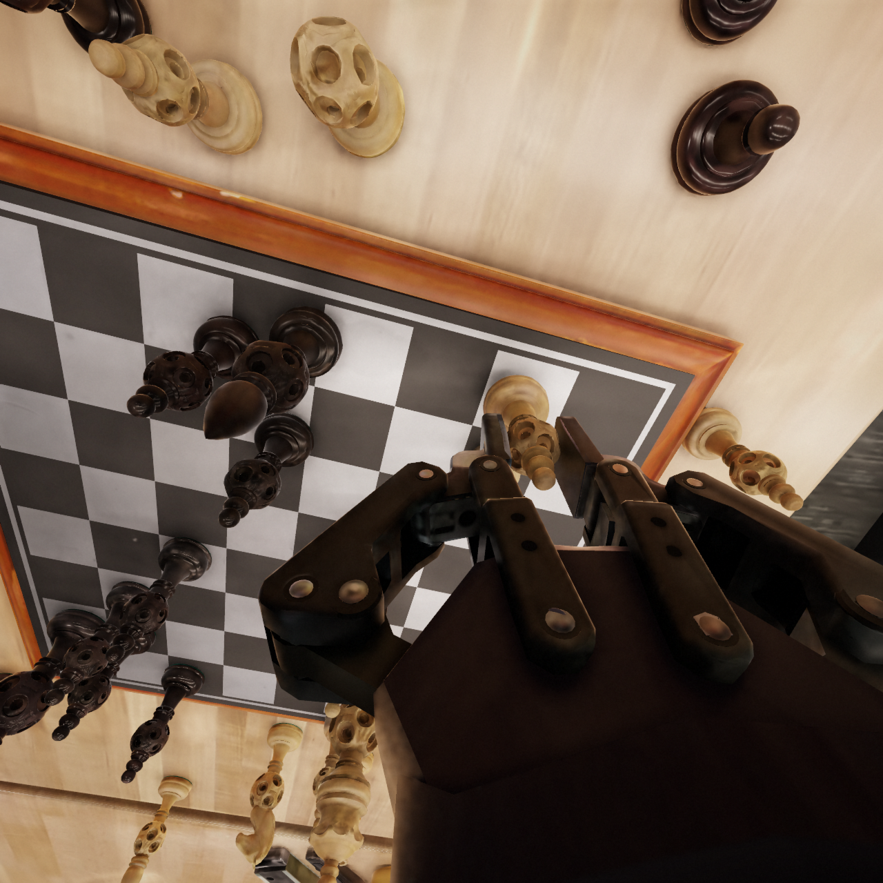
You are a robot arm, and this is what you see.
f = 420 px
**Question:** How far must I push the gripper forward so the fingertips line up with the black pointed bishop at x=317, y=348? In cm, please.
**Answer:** 2.8 cm

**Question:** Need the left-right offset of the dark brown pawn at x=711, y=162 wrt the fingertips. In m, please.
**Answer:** 0.069 m to the right

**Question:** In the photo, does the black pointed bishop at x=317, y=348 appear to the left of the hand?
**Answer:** yep

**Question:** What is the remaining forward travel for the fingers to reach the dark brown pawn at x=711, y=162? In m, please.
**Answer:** 0.046 m

